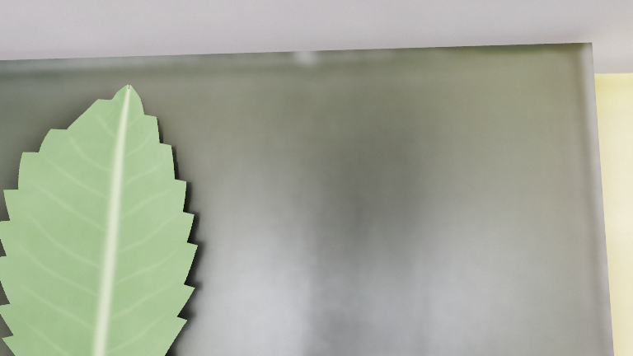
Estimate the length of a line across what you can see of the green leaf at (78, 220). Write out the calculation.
Actual size ≈ 3.4 cm
Edge pixels: (10, 220), (192, 220)
Size in the image = 192 − 10 = 182 px
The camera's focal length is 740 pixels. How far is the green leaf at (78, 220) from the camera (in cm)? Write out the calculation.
Depth = focal length × actual size ÷ size in the image = 740 × 3.4 ÷ 182 = 13.8 cm
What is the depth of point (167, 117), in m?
0.16
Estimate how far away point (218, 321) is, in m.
0.15
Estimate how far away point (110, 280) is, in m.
0.15
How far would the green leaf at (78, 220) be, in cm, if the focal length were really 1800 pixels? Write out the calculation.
Depth = focal length × actual size ÷ size in the image = 1800 × 3.4 ÷ 182 = 33.6 cm
